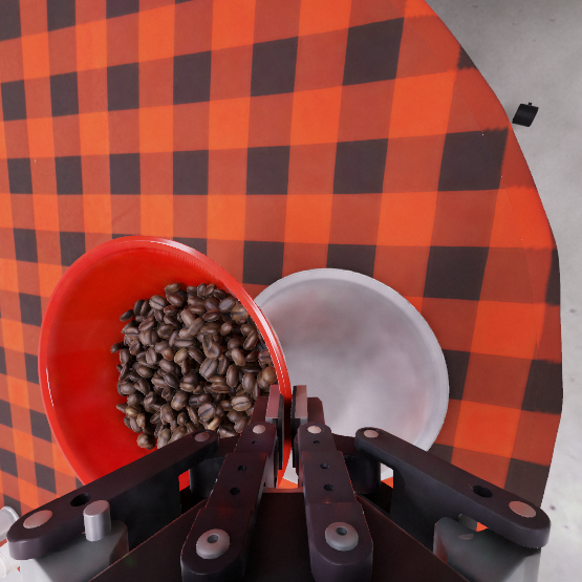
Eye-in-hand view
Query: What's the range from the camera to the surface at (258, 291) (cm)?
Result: I'd say 33.6 cm.
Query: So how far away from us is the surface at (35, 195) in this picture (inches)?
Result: I'd say 17.0 in.
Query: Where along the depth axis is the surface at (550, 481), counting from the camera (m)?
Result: 0.919 m, roughly.
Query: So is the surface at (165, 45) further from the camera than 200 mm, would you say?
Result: yes
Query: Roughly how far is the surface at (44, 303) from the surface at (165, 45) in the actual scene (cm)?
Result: Just about 32.5 cm.
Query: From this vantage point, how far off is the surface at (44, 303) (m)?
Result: The depth is 0.453 m.
